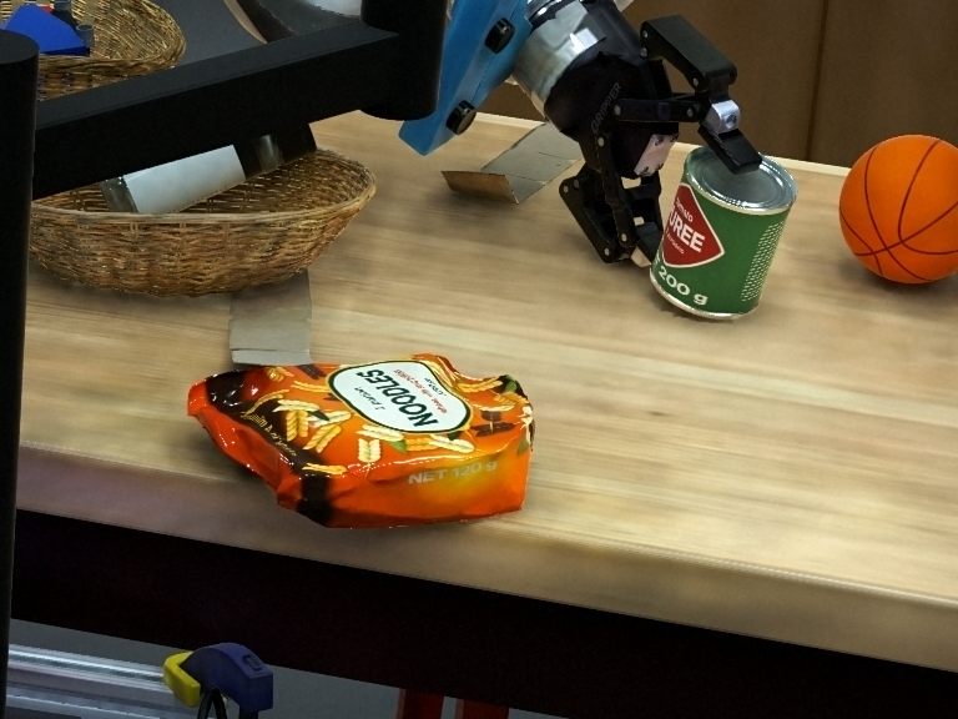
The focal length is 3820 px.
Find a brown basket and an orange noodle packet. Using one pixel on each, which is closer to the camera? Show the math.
Brown basket: pixel (257, 260), depth ≈ 211.3 cm
Orange noodle packet: pixel (358, 469), depth ≈ 185.9 cm
Compare the depths: 185.9 < 211.3
Closer: orange noodle packet
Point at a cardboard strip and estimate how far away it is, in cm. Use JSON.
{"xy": [540, 152], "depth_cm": 239.6}
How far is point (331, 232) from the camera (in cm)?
214.1
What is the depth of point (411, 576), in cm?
192.0
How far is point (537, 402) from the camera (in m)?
2.039
